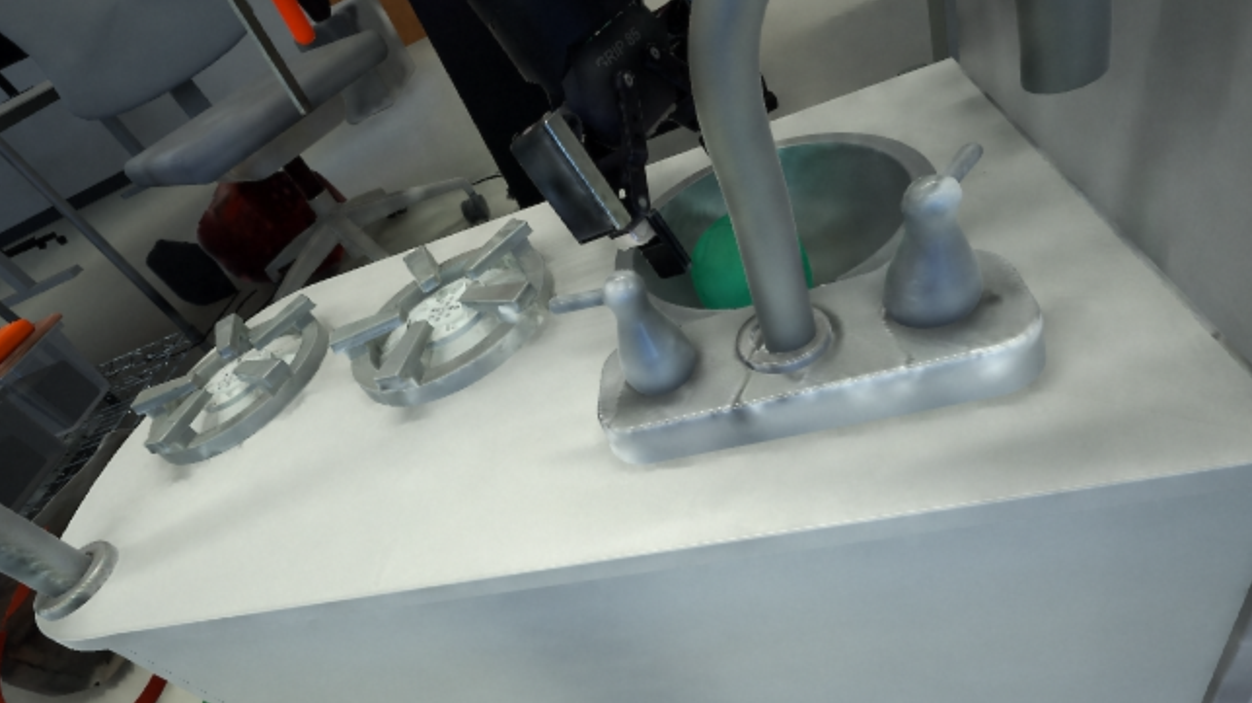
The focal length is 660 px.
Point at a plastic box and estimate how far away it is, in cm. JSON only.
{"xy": [53, 365], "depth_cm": 137.3}
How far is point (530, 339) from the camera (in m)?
0.351
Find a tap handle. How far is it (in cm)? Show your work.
Location: (941, 275)
Edges: (932, 173), (932, 327)
Apparent size = 327 - 173 = 154 px
Physical size ≈ 5.1 cm
Distance = focal length * physical size / apparent size = 660 * 5.1 / 154 = 21.9 cm
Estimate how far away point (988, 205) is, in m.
0.281
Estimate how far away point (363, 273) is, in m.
0.516
